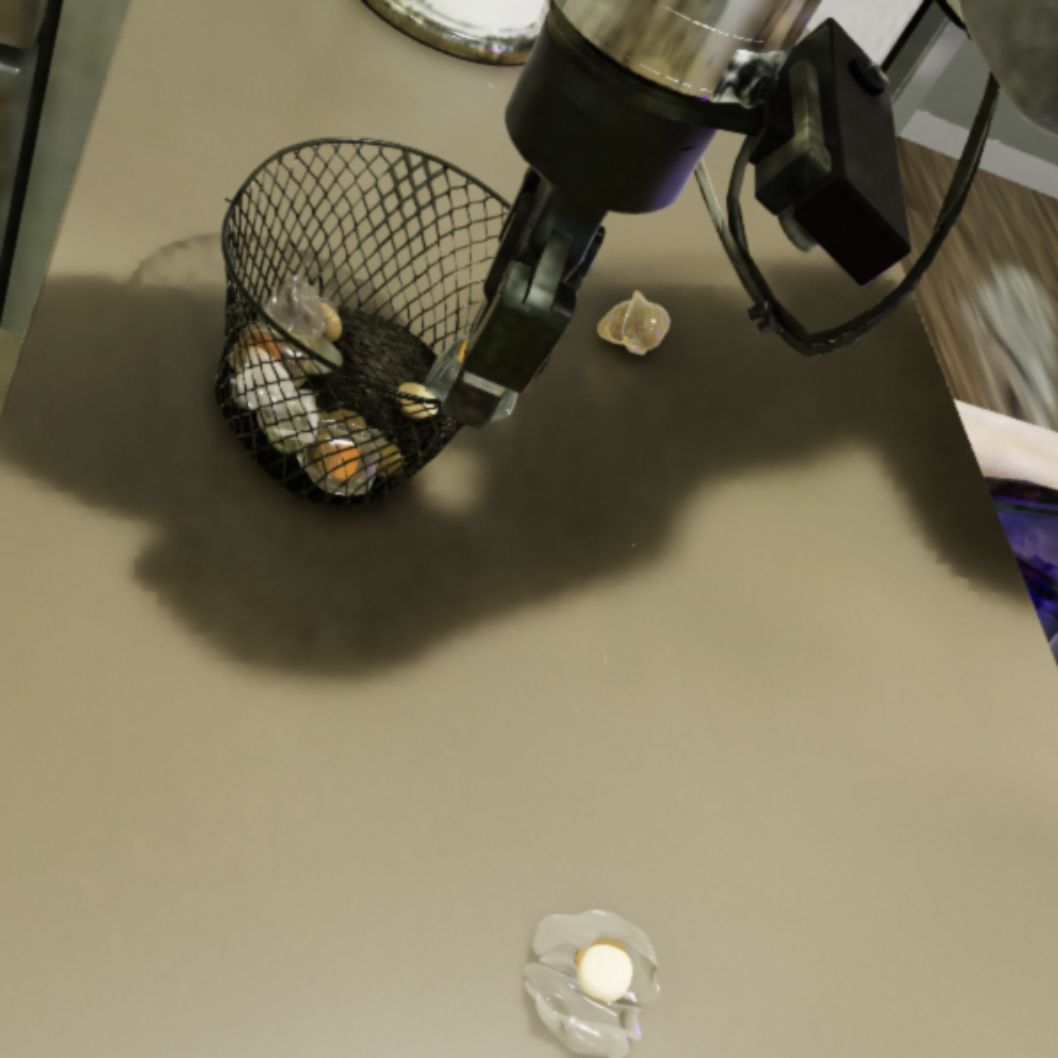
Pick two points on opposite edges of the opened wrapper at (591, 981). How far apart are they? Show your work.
True size ~ 5.4 cm
Opposite edges: (530, 964), (653, 999)
Size in the image = sqrt((653 - 530)**2 + (999 - 964)**2) = 128 px
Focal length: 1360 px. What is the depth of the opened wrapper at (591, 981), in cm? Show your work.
Depth = focal length * true size / size in the image = 1360 * 5.4 / 128 = 57.4 cm
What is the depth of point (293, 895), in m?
0.55
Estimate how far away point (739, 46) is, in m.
0.44
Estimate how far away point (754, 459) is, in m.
0.87
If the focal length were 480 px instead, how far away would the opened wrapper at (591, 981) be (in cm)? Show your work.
Depth = focal length * true size / size in the image = 480 * 5.4 / 128 = 20.2 cm
